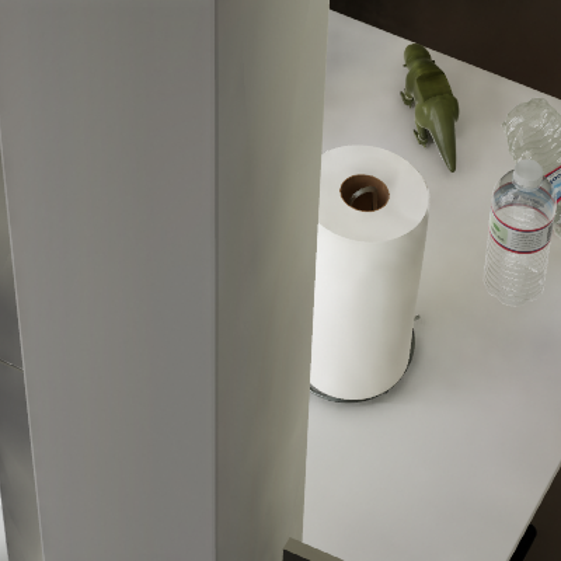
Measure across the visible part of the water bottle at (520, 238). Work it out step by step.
Real span ≈ 6.4 cm
Endpoints: (488, 234), (551, 243)
Span in pixels = √((551 - 488)² + (243 - 234)²) = 64 px
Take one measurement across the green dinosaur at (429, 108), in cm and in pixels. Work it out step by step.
Real span ≈ 4.8 cm
Endpoints: (415, 114), (457, 99)
Span in pixels = √((457 - 415)² + (114 - 99)²) = 45 px
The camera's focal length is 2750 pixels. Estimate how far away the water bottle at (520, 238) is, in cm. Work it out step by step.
Depth = focal length × real span / span in pixels = 2750 × 6.4 / 64 = 275.0 cm
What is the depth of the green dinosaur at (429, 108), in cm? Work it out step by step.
Depth = focal length × real span / span in pixels = 2750 × 4.8 / 45 = 293.3 cm
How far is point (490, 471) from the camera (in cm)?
274.2
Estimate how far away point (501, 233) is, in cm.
276.6
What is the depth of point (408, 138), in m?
2.990
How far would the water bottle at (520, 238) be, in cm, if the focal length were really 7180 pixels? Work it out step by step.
Depth = focal length × real span / span in pixels = 7180 × 6.4 / 64 = 718.0 cm
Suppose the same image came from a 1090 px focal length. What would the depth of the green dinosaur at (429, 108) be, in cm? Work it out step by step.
Depth = focal length × real span / span in pixels = 1090 × 4.8 / 45 = 116.3 cm
